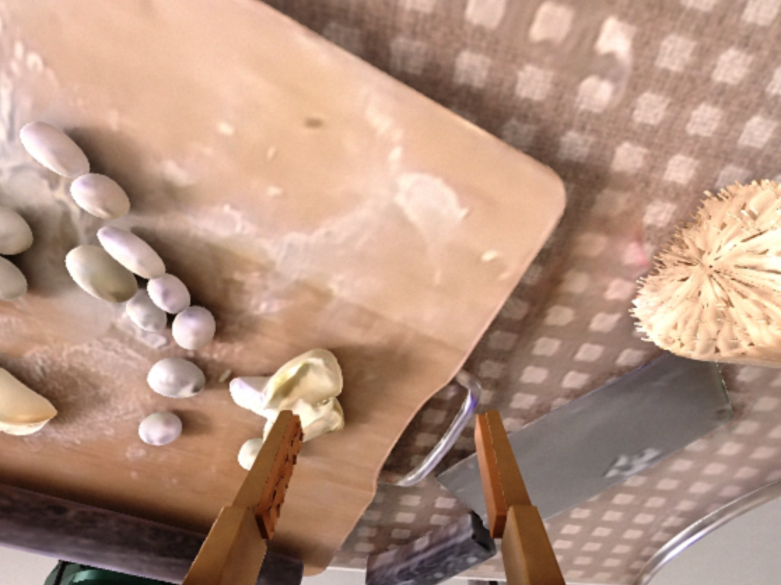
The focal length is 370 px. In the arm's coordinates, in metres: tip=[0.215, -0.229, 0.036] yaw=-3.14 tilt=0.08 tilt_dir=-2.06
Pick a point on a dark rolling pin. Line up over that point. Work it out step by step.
Dark rolling pin: pixel (55, 519)
Spot straight below the gripper: (392, 349)
Offset right in the image ≈ -0.178 m
Offset up in the image ≈ -0.092 m
Image right, in the arm's axes = (cos(yaw), sin(yaw)) = (cos(-3.14), sin(-3.14)) = (-1.000, -0.002)
Image up, in the arm's axes = (-sin(yaw), cos(yaw)) = (0.002, -1.000)
Move = offset right * image right + offset up * image up = -0.178 * (-1.000, -0.002) + (-0.092) * (0.002, -1.000) = (0.178, 0.092) m
Target = tip + move = (0.215, -0.229) + (0.178, 0.092) = (0.393, -0.137) m
Length of the move = sqrt(0.178^2 + 0.092^2) = 0.200 m
Lined up to begin with (within 0.02 m)? 0.200 >= 0.02, so no
